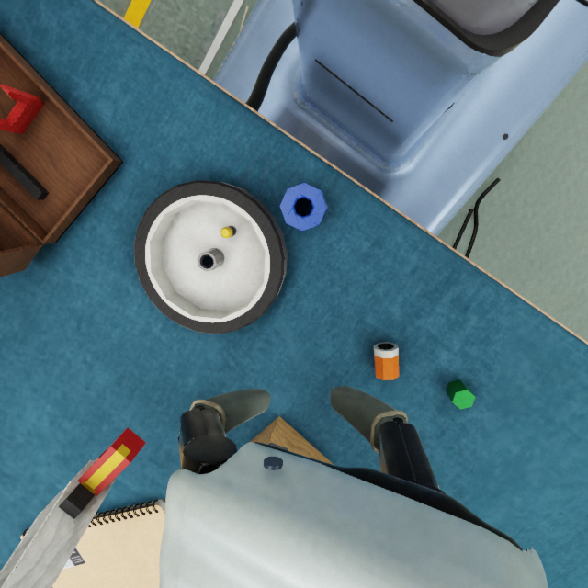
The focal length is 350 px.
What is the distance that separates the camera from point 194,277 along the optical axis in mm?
349

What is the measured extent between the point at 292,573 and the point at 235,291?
28.0cm

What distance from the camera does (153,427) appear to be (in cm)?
40.4

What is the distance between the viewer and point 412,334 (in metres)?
0.34

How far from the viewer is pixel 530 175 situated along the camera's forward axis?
101.6cm

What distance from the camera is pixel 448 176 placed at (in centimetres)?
79.1

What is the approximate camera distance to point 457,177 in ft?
2.59

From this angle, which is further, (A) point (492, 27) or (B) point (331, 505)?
(A) point (492, 27)

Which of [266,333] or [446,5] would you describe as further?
[266,333]

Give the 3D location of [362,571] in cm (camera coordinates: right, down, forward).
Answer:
(1.5, 6.1, 7.7)

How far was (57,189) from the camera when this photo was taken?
34.0 cm

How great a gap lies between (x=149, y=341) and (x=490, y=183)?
1050 mm

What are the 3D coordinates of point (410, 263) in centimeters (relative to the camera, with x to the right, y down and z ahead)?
(10.8, -2.9, 32.8)

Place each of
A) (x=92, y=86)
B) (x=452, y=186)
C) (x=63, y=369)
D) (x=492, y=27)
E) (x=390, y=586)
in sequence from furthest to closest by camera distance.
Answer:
(x=452, y=186)
(x=63, y=369)
(x=92, y=86)
(x=492, y=27)
(x=390, y=586)

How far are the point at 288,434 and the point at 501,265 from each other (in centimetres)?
99.0

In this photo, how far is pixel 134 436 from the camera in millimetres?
232

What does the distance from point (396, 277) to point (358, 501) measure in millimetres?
261
